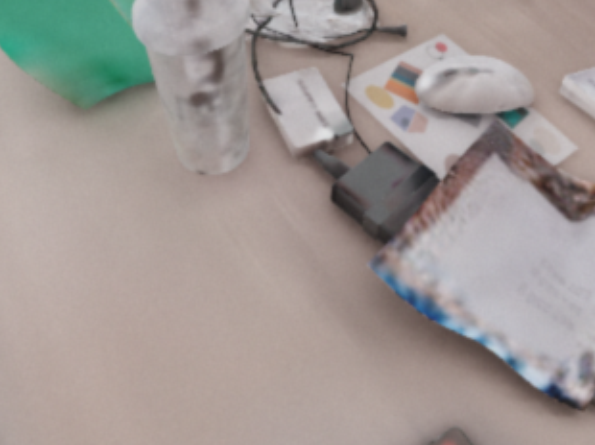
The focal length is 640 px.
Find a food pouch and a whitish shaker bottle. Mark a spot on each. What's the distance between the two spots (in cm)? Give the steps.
Food pouch: pixel (551, 323), depth ≈ 48.9 cm
Whitish shaker bottle: pixel (223, 131), depth ≈ 54.9 cm
Offset across the image ≈ 31.8 cm
Depth offset = 54.9 - 48.9 = 6.0 cm
Straight-line distance = √(offset across the image² + depth offset²) = √(31.8² + 6.0²) = 32.4 cm
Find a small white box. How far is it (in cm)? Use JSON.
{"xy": [313, 131], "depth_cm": 60.4}
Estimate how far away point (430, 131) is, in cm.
62.8
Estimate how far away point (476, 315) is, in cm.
48.6
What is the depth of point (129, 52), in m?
0.607
